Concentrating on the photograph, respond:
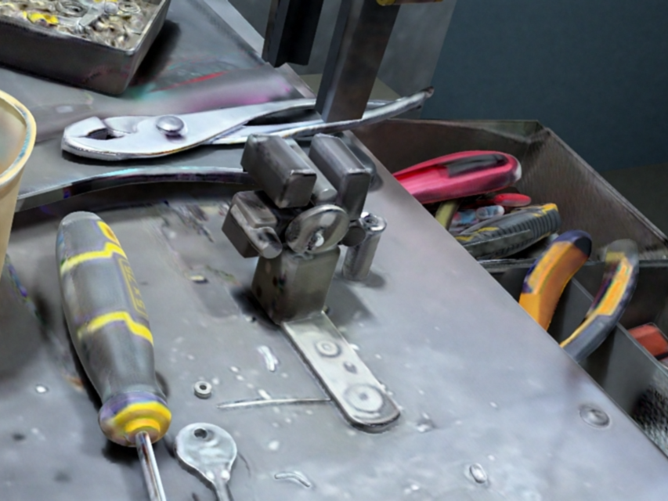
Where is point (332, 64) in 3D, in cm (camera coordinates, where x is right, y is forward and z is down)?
(-0.1, 55.2, -8.6)

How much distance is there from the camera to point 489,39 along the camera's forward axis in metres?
2.336

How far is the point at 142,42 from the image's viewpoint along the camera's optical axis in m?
0.583

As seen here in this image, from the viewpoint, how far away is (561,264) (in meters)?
0.647

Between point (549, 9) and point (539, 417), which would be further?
point (549, 9)

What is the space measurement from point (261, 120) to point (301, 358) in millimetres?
171

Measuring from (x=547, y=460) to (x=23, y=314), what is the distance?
20.4 cm

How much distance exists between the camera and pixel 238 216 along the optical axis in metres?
0.460

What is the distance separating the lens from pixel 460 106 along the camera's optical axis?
7.916 feet

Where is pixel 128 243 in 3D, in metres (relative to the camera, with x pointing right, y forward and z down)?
(-0.085, 0.499, -0.003)

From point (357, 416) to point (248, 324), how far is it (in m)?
0.063

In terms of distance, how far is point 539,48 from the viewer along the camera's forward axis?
2428 mm

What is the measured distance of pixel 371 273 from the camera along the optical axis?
52.2cm

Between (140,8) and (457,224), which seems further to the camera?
(457,224)

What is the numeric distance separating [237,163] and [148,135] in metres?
0.043

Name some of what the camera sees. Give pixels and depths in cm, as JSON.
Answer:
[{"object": "dark grey metal fixture", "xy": [276, 215], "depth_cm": 45.7}, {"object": "orange pliers", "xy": [618, 254], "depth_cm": 63.9}, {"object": "slip joint pliers", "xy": [127, 145], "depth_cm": 53.2}, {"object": "silver key", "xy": [213, 470], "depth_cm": 40.3}]

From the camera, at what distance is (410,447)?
440mm

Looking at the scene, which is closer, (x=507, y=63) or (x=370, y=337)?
(x=370, y=337)
